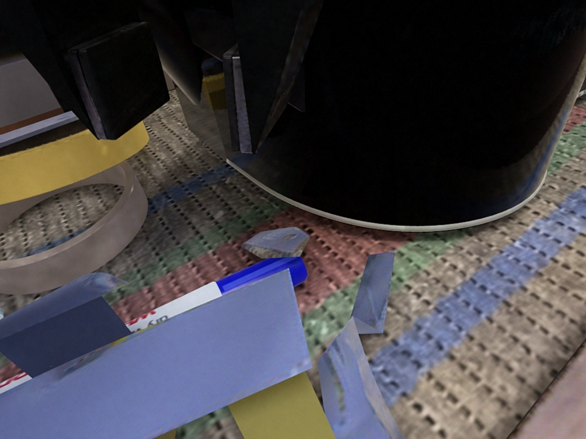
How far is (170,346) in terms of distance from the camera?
0.253 feet

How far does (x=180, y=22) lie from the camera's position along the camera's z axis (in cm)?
15.0

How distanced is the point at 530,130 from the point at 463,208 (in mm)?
33

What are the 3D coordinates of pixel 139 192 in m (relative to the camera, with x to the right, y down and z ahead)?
(-0.073, -0.013, 0.179)

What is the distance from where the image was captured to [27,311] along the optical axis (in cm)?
8.4

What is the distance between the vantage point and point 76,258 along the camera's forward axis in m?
0.15

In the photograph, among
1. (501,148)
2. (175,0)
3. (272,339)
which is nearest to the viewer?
(272,339)

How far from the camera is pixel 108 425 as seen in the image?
6.5cm

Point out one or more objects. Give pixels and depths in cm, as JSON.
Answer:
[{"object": "small blue-grey hexagonal plate", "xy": [289, 247], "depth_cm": 13.4}, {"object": "blue-grey strip", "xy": [342, 421], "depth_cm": 8.4}, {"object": "long flat light-blue strip", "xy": [111, 397], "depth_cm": 7.1}]

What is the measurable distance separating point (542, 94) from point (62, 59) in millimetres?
127

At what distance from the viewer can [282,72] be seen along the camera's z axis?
7.0 cm

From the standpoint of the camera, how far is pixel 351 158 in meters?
0.13

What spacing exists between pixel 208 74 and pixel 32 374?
4.85 inches

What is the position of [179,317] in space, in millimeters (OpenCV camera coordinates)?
(-26, 22, 85)

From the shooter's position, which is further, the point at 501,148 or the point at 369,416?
the point at 501,148

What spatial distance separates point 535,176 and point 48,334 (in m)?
0.16

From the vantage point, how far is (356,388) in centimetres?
8.7

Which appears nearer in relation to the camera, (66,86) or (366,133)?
(66,86)
